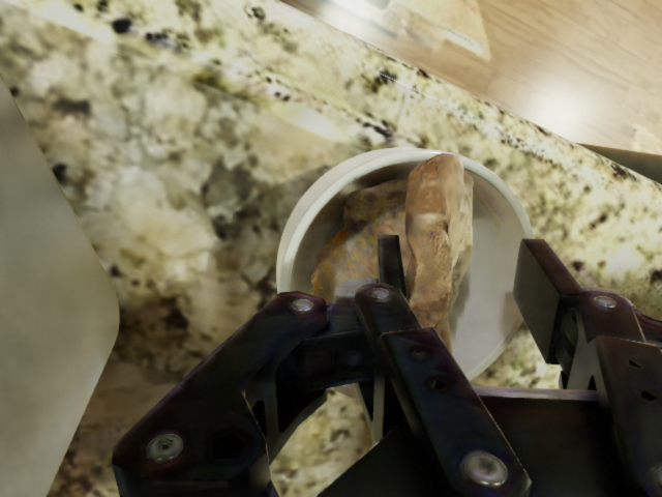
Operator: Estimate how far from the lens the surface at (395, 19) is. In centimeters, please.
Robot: approx. 109.8 cm
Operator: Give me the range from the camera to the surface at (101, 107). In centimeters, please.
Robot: approx. 21.4 cm
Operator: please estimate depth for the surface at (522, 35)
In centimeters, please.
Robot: approx. 116.3 cm
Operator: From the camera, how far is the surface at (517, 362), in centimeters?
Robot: approx. 29.5 cm
